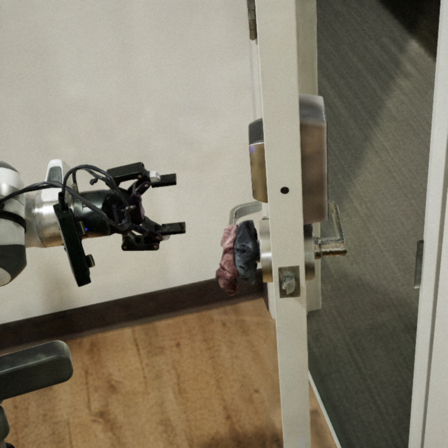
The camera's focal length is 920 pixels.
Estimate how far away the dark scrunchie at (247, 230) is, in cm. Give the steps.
Physical size ≈ 9.3 cm
Edges: (245, 220), (247, 283)
Size in the image = √((247 − 245)² + (283 − 220)²) = 63 px
Distance = focal length × physical size / size in the image = 920 × 9.3 / 63 = 135.8 cm
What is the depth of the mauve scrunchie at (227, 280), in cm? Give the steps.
Physical size ≈ 10.1 cm
Edges: (225, 225), (227, 293)
Size in the image = √((227 − 225)² + (293 − 225)²) = 68 px
Distance = focal length × physical size / size in the image = 920 × 10.1 / 68 = 136.6 cm
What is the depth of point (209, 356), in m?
2.499
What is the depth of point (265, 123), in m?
1.120
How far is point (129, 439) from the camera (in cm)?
229.5
